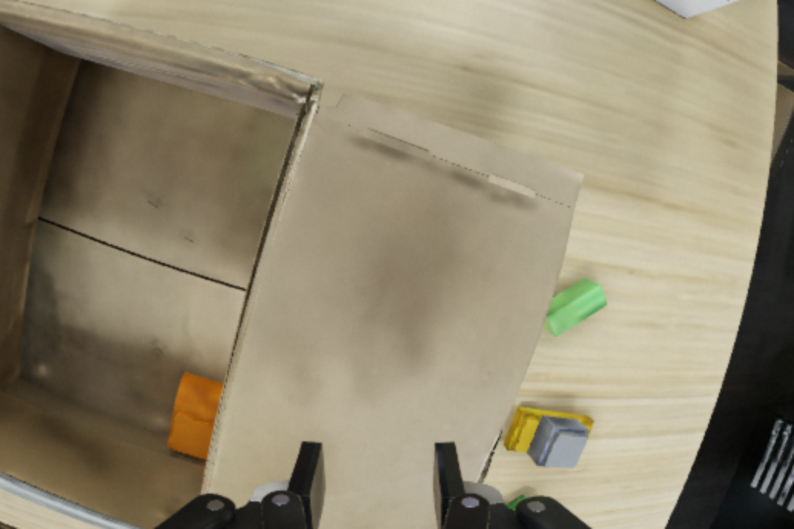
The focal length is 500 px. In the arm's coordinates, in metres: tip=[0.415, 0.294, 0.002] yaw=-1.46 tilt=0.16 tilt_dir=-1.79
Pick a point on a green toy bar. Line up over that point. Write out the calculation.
Green toy bar: pixel (588, 303)
Going straight down, the gripper lands at: (367, 418)
Offset right in the image: about 0.154 m
Offset up in the image: about 0.023 m
Image right, in the arm's axes = (cos(yaw), sin(yaw)) = (cos(-1.46), sin(-1.46)) = (0.111, -0.994)
Image up, in the arm's axes = (-sin(yaw), cos(yaw)) = (0.994, 0.111)
Move = offset right * image right + offset up * image up = 0.154 * (0.111, -0.994) + 0.023 * (0.994, 0.111) = (0.040, -0.151) m
New position = tip + move = (0.415, 0.294) + (0.040, -0.151) = (0.455, 0.143) m
Distance to move = sqrt(0.040^2 + (-0.151)^2) = 0.156 m
Lined up before the move (within 0.02 m)? 0.156 >= 0.02, so no
